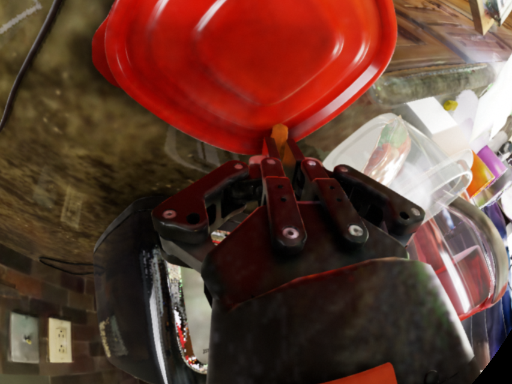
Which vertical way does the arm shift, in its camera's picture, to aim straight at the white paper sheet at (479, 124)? Up.
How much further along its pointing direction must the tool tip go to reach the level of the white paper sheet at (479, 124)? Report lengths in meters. 0.082 m.
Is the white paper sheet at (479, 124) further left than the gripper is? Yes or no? No.
